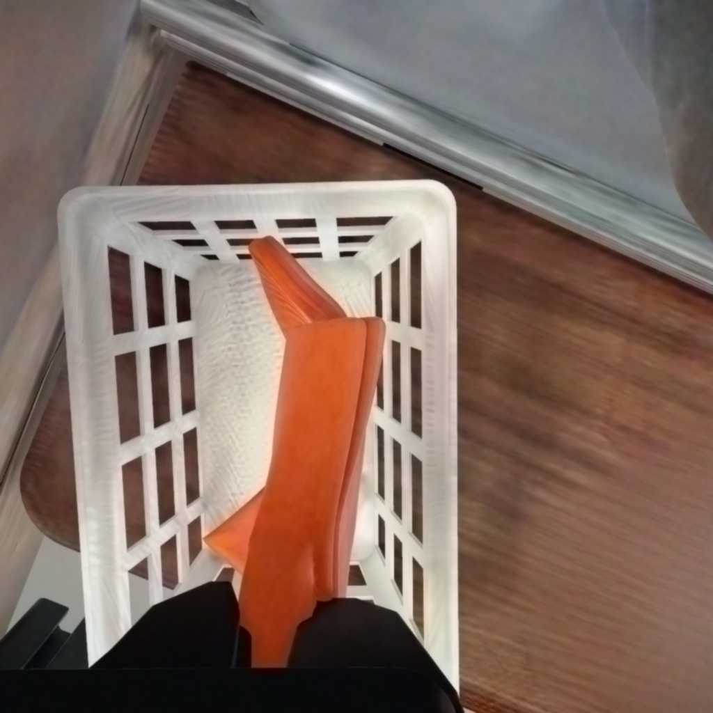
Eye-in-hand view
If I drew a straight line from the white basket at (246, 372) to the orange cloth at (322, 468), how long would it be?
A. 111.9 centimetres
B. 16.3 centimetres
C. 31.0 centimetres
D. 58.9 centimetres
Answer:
B
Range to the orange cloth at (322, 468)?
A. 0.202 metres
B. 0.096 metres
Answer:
B
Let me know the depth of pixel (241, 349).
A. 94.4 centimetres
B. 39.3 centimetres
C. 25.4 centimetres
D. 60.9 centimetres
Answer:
C
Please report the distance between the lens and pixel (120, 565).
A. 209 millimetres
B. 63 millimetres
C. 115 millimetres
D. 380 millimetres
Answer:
A
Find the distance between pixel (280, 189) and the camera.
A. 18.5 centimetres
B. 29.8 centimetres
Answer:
A
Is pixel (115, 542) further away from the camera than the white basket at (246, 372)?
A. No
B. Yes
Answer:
A
